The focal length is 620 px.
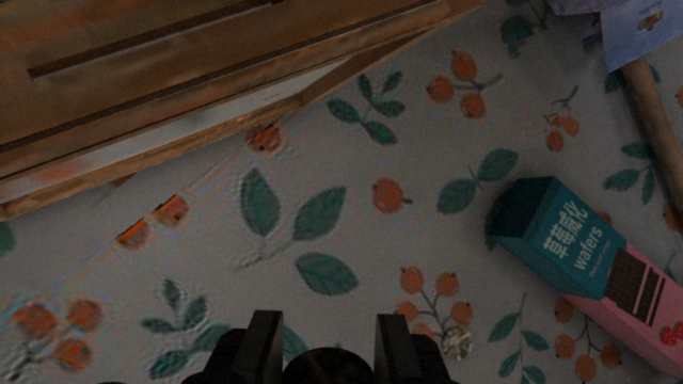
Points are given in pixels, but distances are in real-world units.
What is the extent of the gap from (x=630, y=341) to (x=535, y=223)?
0.148 m

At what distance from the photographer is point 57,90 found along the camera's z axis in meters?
0.177

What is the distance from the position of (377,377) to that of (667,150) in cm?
44.7

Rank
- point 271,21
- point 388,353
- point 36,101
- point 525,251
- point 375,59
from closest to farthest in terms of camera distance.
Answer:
1. point 388,353
2. point 36,101
3. point 271,21
4. point 375,59
5. point 525,251

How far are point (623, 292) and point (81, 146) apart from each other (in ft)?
1.322

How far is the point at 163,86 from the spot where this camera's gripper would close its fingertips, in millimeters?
94

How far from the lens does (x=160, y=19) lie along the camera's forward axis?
18.6 centimetres

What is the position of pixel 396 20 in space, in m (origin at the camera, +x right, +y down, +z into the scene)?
(0.019, -0.058, 0.211)

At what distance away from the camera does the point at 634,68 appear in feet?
1.629

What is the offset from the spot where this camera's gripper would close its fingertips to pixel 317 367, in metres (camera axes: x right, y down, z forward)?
(-0.003, 0.005, 0.012)

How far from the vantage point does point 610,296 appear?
45.1 cm

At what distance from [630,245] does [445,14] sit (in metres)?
0.314

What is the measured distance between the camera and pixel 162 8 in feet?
0.612

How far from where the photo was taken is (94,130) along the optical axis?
180 millimetres

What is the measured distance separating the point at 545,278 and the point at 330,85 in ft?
0.795

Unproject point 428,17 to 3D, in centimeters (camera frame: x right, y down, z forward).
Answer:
(3.0, -6.0, 21.5)

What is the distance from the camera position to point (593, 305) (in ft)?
1.521

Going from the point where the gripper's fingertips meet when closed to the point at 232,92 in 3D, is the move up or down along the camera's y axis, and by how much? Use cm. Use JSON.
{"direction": "up", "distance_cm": 7.2}

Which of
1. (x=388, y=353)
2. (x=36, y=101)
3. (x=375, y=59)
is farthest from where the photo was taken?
(x=375, y=59)

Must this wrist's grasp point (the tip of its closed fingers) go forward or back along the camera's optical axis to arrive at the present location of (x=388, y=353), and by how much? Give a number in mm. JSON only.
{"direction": "back", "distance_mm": 21}

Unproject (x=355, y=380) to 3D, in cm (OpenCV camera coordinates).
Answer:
(0.4, 4.9, 16.1)

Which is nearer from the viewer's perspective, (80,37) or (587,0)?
(80,37)

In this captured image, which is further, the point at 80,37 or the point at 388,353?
the point at 80,37

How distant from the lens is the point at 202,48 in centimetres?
19.0

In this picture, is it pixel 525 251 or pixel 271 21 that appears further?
pixel 525 251

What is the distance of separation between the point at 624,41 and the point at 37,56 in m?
0.431

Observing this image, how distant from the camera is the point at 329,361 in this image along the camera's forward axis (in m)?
0.166
